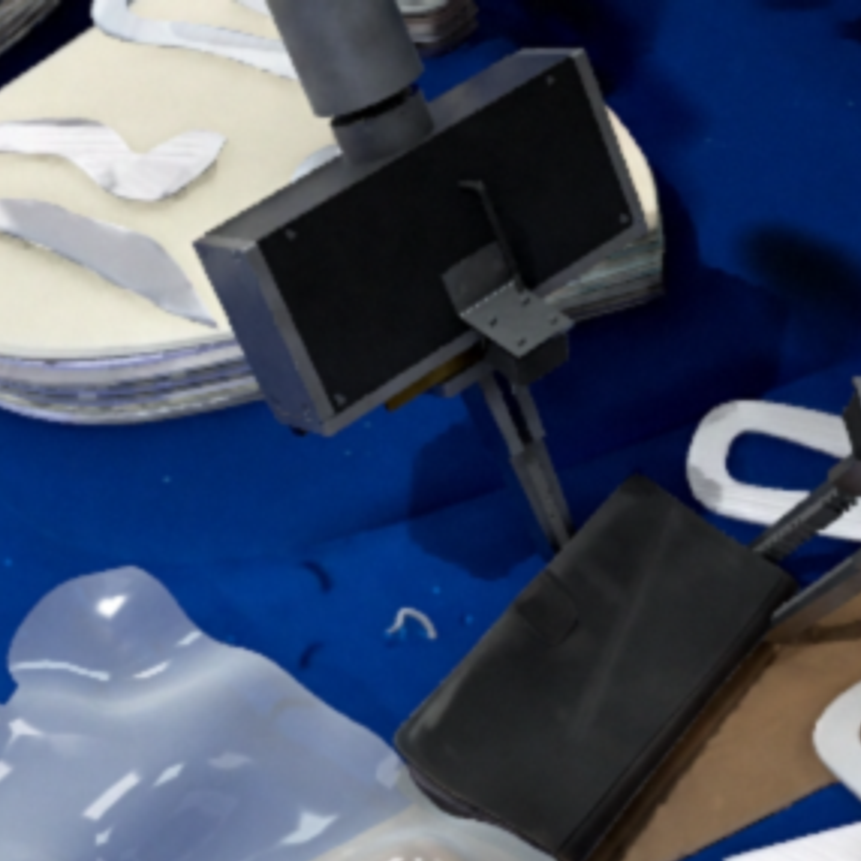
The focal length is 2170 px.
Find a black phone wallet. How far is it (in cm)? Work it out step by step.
Position in the image: (582, 727)
Edges: (509, 607), (677, 742)
Size in pixels = sqrt((677 - 509)**2 + (742 - 607)**2) = 216 px
True size ~ 8.3 cm
Depth = focal length * true size / size in pixels = 2170 * 8.3 / 216 = 83.4 cm
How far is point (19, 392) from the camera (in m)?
0.937
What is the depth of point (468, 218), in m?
0.802
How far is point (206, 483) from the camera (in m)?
0.929
